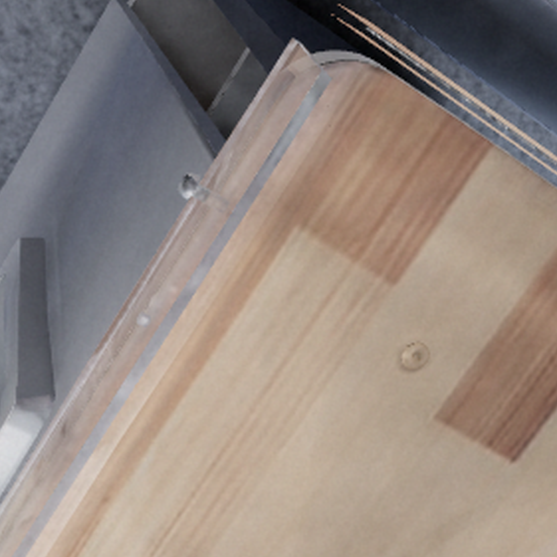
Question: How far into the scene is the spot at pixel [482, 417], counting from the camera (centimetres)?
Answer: 29.4 cm

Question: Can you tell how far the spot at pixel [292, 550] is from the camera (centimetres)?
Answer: 29.7 cm

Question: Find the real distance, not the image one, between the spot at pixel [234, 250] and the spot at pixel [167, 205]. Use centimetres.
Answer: 13.3 cm

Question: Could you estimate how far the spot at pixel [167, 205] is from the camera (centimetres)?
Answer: 39.4 cm

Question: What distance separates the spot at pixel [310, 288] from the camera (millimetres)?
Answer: 272 mm

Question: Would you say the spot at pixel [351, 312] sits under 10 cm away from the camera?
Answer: no

